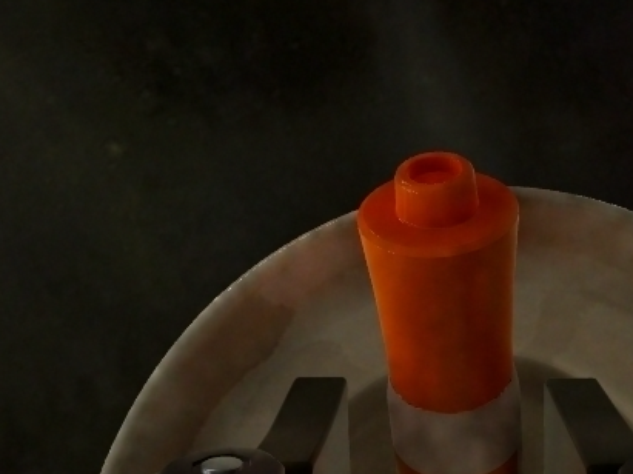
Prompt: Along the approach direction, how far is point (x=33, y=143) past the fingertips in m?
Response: Point (x=33, y=143): 0.090 m.

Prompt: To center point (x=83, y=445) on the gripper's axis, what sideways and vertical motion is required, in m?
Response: Shift 0.074 m to the left and 0.020 m down.

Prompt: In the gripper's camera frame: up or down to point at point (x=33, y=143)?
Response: Up in the wrist-cam view.

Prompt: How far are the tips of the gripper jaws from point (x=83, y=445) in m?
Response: It's 0.100 m.

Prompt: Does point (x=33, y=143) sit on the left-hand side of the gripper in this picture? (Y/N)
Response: Y

